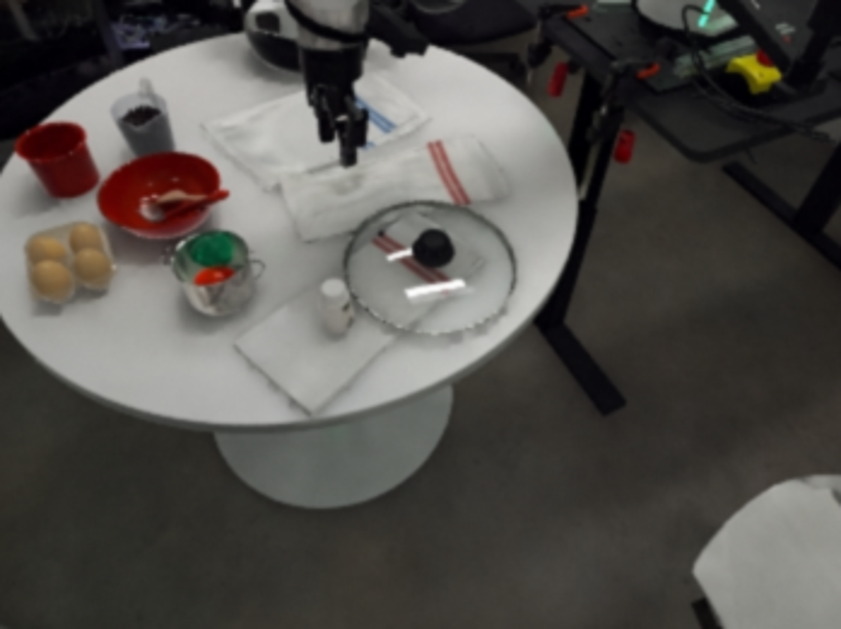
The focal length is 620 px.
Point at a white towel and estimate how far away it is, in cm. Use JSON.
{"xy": [449, 177], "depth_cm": 101.5}
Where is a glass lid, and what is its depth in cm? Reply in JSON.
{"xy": [466, 268], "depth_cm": 84.9}
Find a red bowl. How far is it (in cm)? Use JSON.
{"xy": [169, 177], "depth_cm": 94.3}
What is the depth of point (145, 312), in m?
0.803
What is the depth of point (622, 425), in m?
1.511
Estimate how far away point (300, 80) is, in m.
1.178
